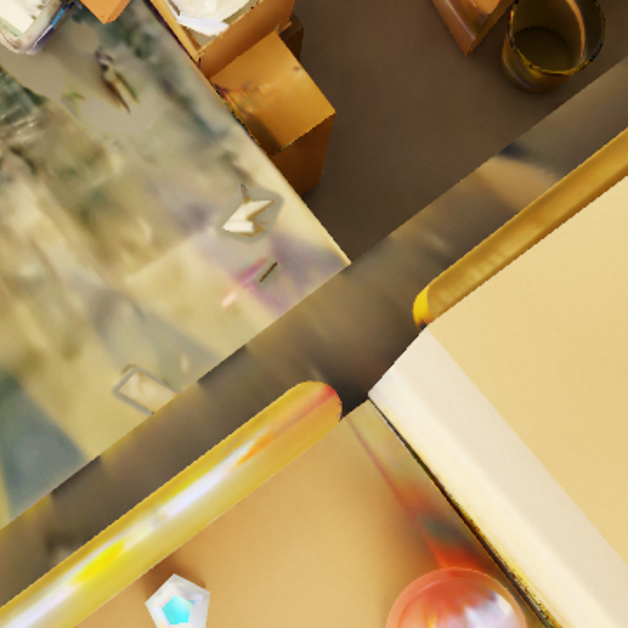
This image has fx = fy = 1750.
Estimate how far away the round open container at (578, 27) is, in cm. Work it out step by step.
Actual size ≈ 21.4 cm
Edges: (504, 47), (601, 47)
Apparent size = 601 − 504 = 97 px
Depth = focal length × actual size / apparent size = 1750 × 21.4 / 97 = 386.1 cm
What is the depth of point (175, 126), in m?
3.285
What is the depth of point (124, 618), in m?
2.777
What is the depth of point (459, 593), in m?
2.663
